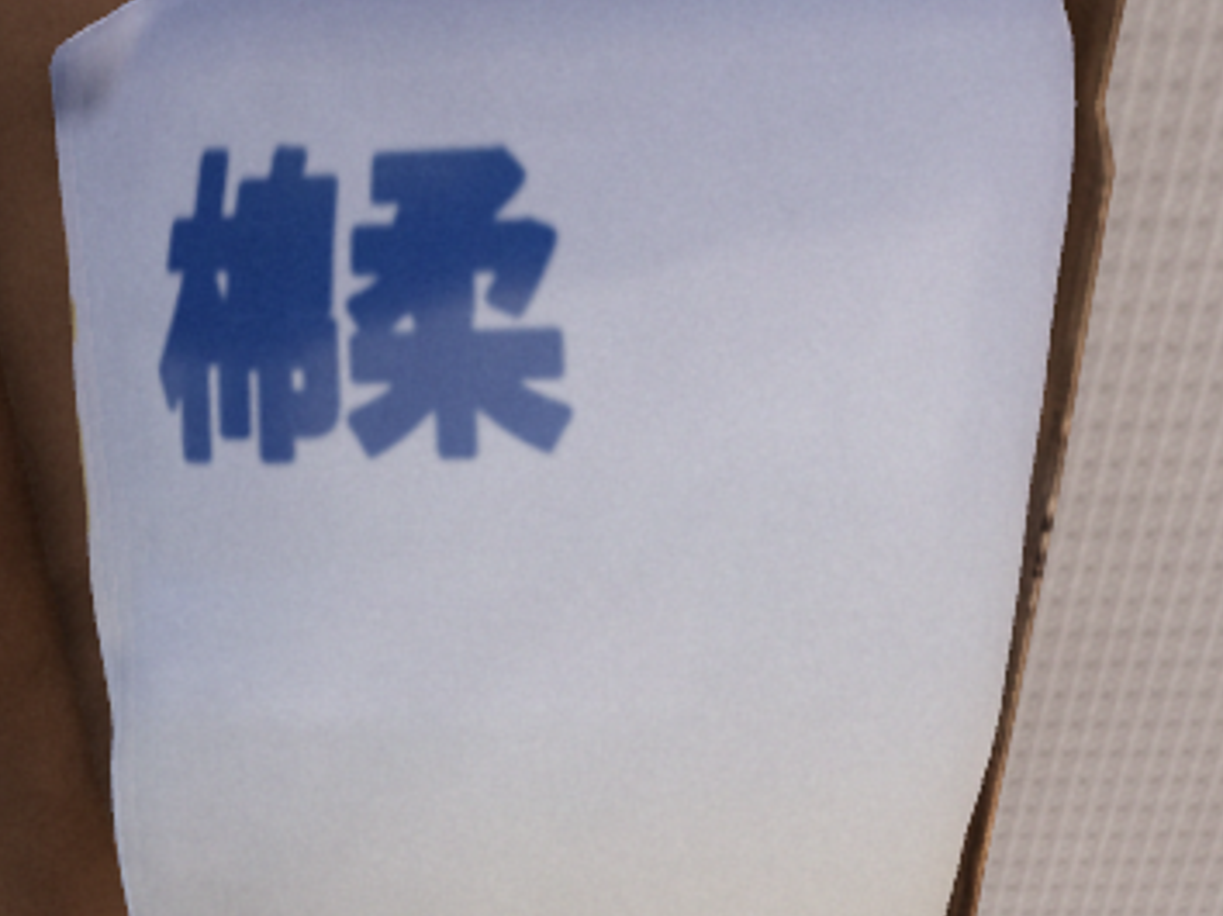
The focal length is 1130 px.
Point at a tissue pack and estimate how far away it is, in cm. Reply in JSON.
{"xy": [513, 620], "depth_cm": 9.3}
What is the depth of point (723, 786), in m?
0.097
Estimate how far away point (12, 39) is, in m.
0.284
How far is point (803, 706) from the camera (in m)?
0.094
